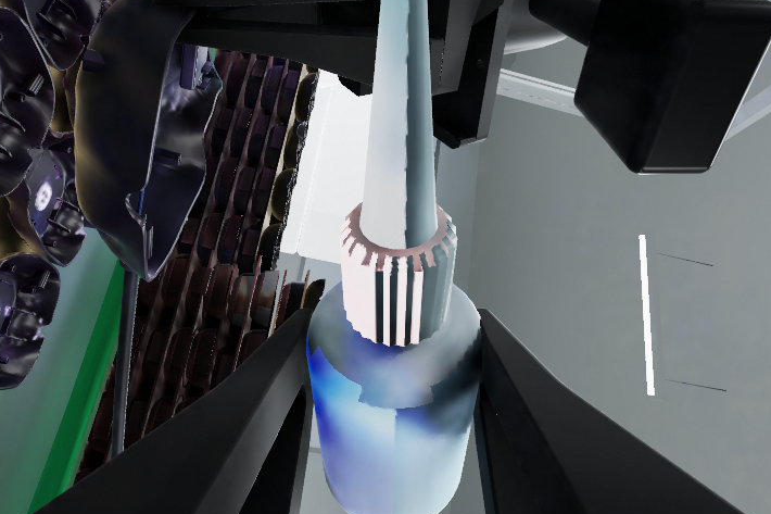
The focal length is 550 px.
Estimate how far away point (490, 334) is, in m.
0.096
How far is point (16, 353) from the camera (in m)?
0.417
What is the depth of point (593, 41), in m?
0.151
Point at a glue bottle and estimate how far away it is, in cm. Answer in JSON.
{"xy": [411, 401], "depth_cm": 8.9}
